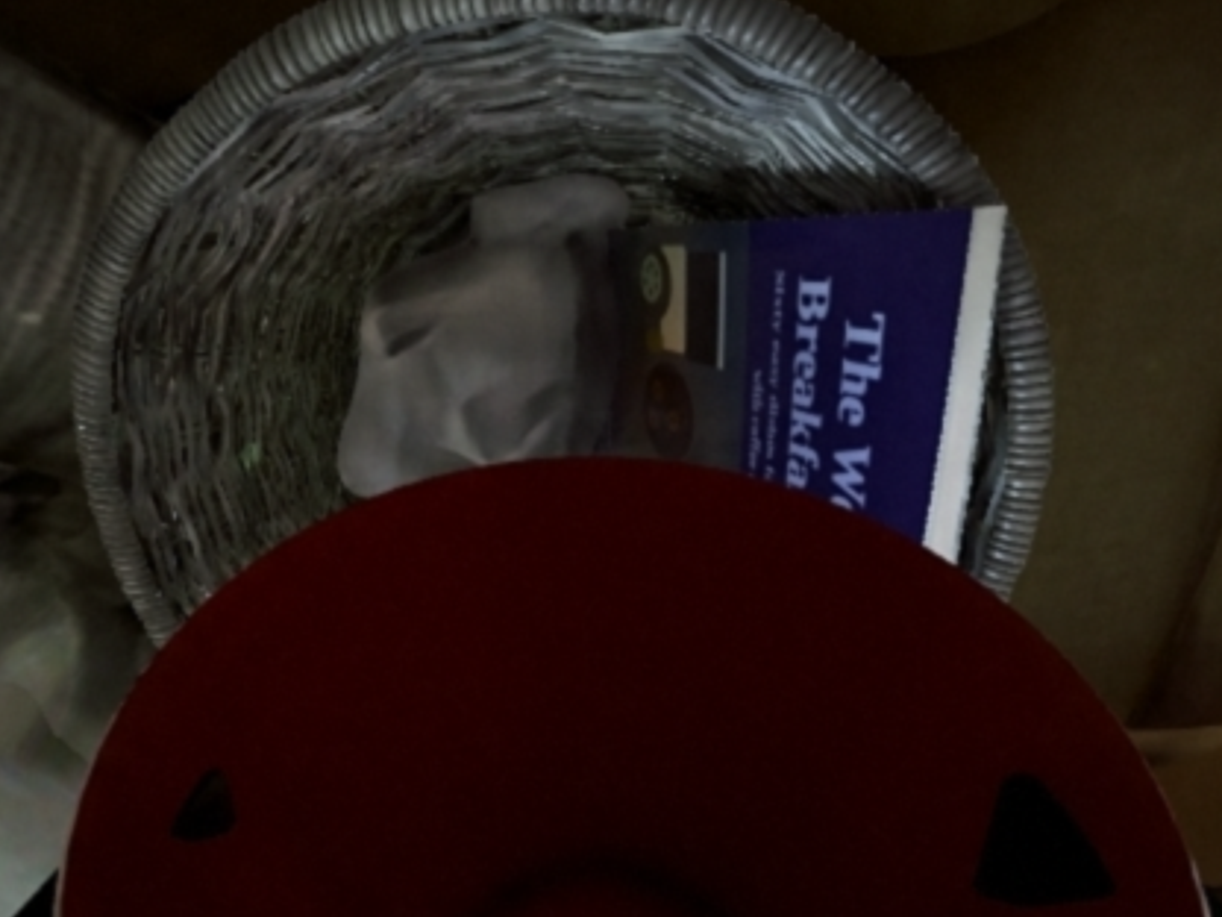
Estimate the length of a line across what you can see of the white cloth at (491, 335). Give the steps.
Real span ≈ 11.6 cm
Edges: (361, 327), (619, 344)
Apparent span = √((619 − 361)² + (344 − 327)²) = 259 px
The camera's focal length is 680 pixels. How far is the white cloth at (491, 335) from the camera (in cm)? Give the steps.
Depth = focal length × real span / apparent span = 680 × 11.6 / 259 = 30.5 cm
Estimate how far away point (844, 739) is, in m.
0.090
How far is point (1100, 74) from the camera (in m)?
0.355
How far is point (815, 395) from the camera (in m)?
0.201
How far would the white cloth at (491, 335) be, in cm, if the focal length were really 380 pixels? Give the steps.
Depth = focal length × real span / apparent span = 380 × 11.6 / 259 = 17.0 cm
